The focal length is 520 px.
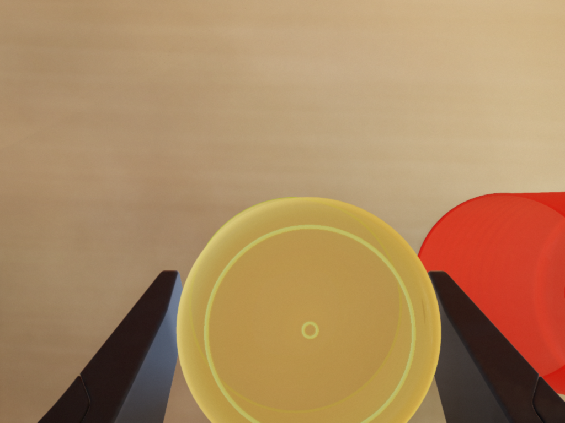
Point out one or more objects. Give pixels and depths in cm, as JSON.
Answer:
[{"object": "yellow plastic cup", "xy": [388, 313], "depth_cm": 10.3}]

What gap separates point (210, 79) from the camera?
0.22m

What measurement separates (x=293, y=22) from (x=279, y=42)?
0.01 m

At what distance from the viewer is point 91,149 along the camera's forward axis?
0.22 meters

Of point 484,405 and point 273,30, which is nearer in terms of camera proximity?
point 484,405

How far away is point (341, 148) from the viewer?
216mm

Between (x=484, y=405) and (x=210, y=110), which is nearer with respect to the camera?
(x=484, y=405)

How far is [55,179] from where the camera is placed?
0.706ft

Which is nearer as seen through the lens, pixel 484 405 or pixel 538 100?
pixel 484 405

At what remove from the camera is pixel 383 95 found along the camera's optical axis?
8.59 inches

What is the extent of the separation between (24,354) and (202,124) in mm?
118

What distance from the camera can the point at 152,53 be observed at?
0.725 ft

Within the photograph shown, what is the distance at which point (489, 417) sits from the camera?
0.10m

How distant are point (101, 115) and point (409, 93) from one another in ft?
0.43

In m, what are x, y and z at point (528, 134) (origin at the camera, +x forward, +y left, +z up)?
(0.216, -0.103, 0.032)

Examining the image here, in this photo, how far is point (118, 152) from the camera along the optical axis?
21.6 cm

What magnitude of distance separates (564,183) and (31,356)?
229mm

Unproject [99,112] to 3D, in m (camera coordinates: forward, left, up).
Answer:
(0.218, 0.078, 0.042)
